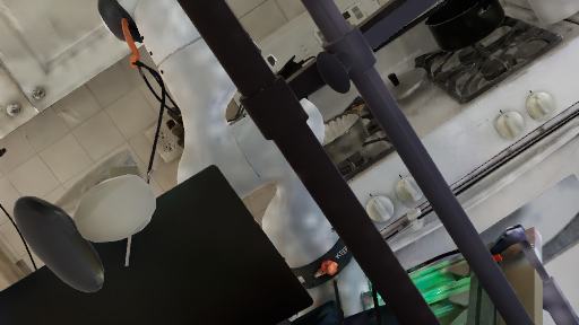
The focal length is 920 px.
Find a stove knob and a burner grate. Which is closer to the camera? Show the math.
Stove knob: pixel (378, 212), depth ≈ 198.0 cm
Burner grate: pixel (508, 38), depth ≈ 221.0 cm
Compare the depths: 198.0 < 221.0
Answer: stove knob
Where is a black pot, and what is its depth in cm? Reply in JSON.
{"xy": [467, 28], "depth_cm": 220.9}
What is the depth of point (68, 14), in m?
2.158
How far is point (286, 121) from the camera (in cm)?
102.9
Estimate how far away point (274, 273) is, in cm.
119.6
